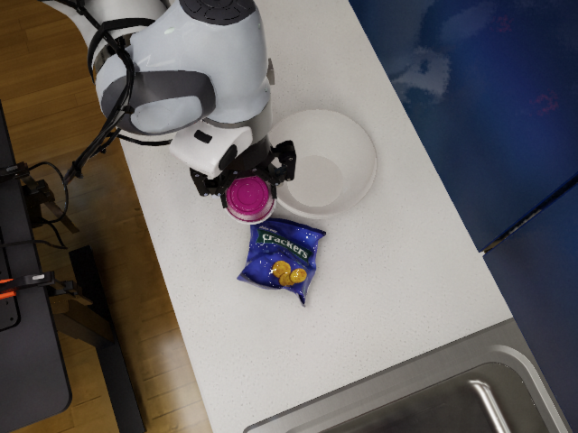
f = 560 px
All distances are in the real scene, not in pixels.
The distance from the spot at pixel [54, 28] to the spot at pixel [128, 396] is 142 cm.
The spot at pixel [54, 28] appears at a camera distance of 216 cm.
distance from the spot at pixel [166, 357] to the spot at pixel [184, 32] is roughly 141 cm
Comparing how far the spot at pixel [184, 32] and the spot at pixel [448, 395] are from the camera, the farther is the spot at pixel [448, 395].
